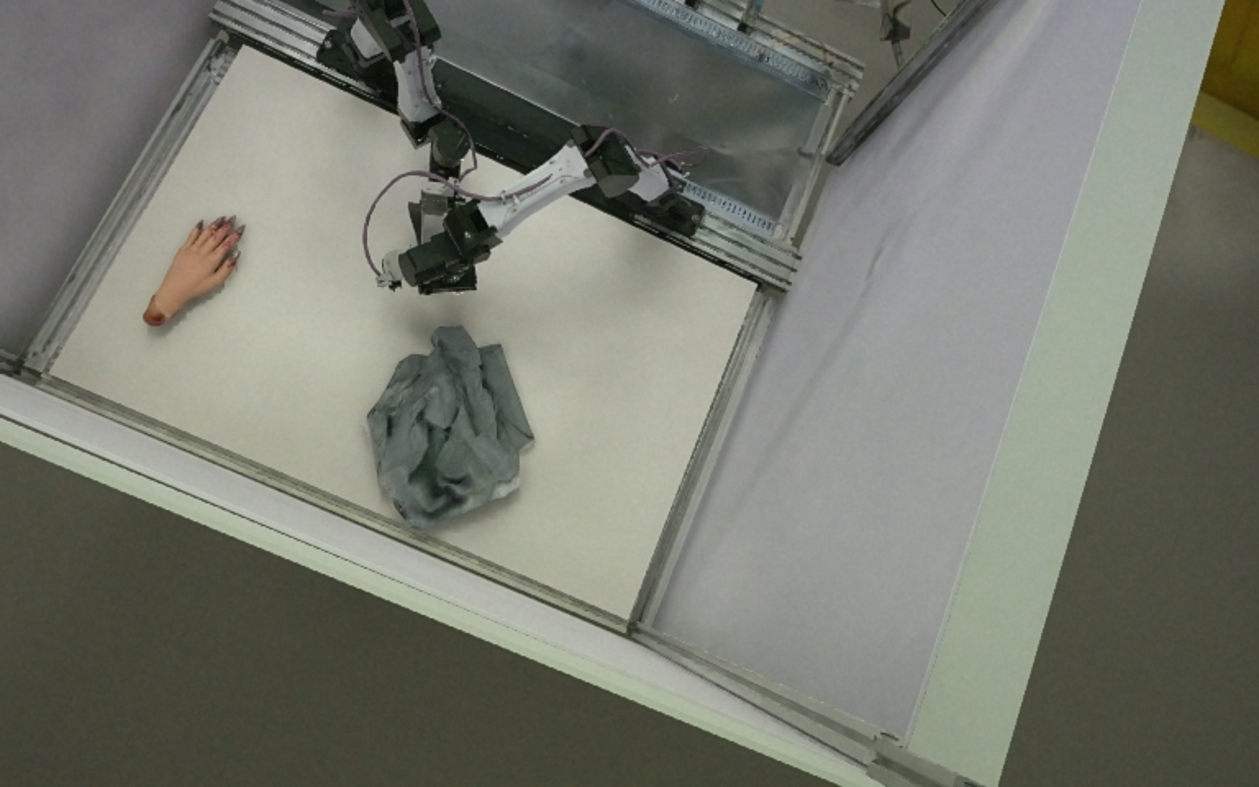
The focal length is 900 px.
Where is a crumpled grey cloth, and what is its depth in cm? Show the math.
Pixel: (436, 435)
Edge pixels: (418, 354), (473, 507)
Size in the image = sqrt((473 - 418)^2 + (507 - 354)^2) = 163 px
True size ≈ 31.0 cm
Depth = focal length * true size / size in the image = 900 * 31.0 / 163 = 171.2 cm
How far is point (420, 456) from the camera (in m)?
1.580
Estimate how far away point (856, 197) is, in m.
1.648
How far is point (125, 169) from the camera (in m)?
1.682
